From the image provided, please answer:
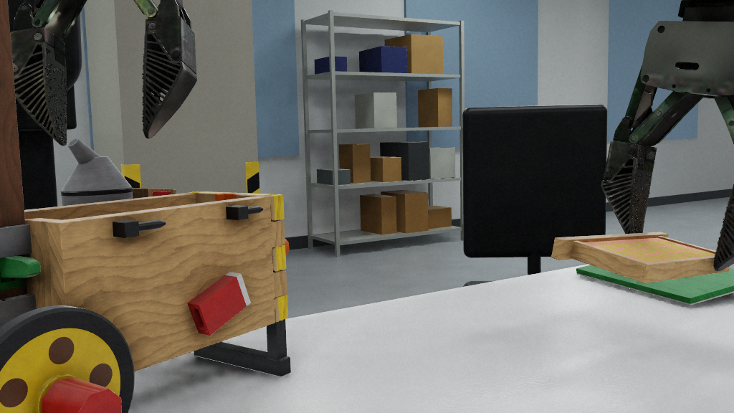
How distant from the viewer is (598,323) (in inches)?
21.24

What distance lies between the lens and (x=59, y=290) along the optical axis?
0.317 metres

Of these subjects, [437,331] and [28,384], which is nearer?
[28,384]

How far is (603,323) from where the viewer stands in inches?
21.23

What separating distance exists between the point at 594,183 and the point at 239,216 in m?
1.779

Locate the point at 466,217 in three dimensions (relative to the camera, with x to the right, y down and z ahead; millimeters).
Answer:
(297, 33, 2039)

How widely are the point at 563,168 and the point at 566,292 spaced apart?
1.427 m

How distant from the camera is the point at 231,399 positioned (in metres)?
0.402

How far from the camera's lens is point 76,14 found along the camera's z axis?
0.481 m

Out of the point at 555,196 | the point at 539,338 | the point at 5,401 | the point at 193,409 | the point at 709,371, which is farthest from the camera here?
the point at 555,196

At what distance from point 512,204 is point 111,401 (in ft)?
5.973

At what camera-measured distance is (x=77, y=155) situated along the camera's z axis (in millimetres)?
440

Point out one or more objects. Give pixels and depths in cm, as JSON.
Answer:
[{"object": "green toy component", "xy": [27, 269], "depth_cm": 30.8}, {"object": "black bracket", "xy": [264, 364], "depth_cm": 44.3}]

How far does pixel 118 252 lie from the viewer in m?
0.337

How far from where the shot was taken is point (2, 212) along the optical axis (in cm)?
31.9

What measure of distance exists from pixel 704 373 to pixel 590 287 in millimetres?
244

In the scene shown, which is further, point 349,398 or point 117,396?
point 349,398

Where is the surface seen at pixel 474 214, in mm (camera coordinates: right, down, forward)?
(320, 22, 2032)
